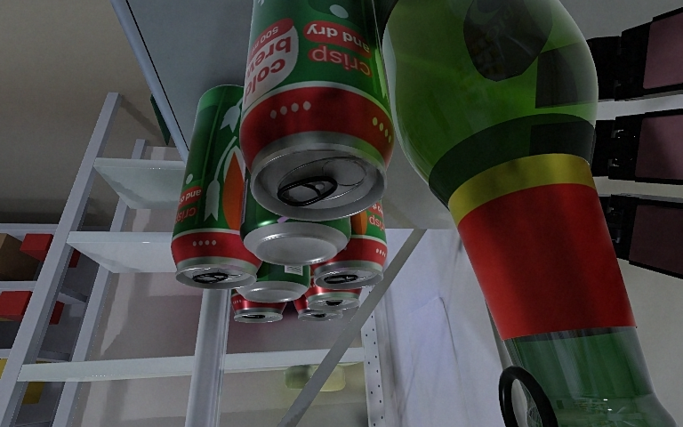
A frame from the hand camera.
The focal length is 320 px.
Prompt: Estimate the distance from the camera to the tall green red can located at <342, 133>. Use centimeters. A rough figure will do.
Response: 11

Prompt: Say how far the point at <295, 243> is from the point at <245, 234>. Use centimeters. A rough figure will do.
Response: 3

Prompt: Tell me if the point at <378, 156> is farther away than the green bottle located at <534, 136>. Answer yes or no.
Response: yes

Prompt: Distance from camera: which is greater, the point at <295, 243> or the point at <314, 36>?
Response: point at <295, 243>

